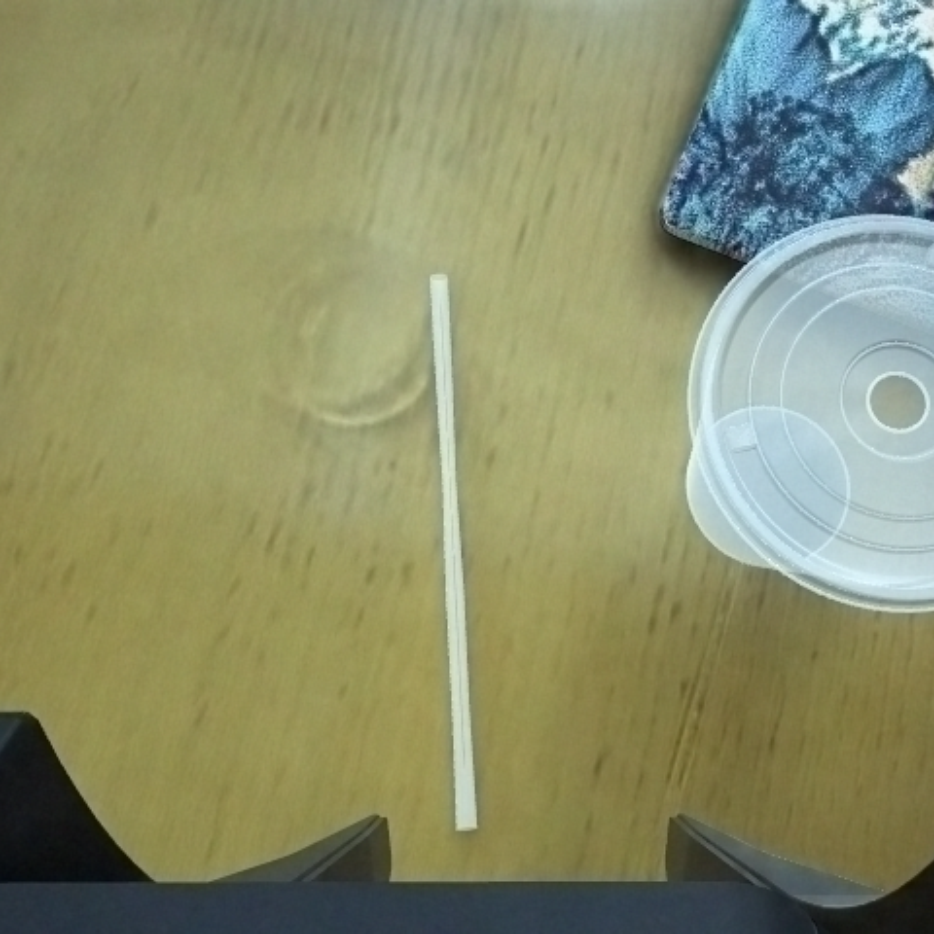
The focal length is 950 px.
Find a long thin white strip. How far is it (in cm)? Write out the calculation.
Position in the image: (460, 643)
Edges: (440, 274), (466, 830)
Span in the image = √((466 - 440)² + (830 - 274)²) = 557 px
Actual span ≈ 19.7 cm
Distance from the camera = focal length × actual span / span in the image = 950 × 19.7 / 557 = 33.6 cm
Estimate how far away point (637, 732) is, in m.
0.331
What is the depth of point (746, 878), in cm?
10.6
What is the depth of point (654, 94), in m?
0.375
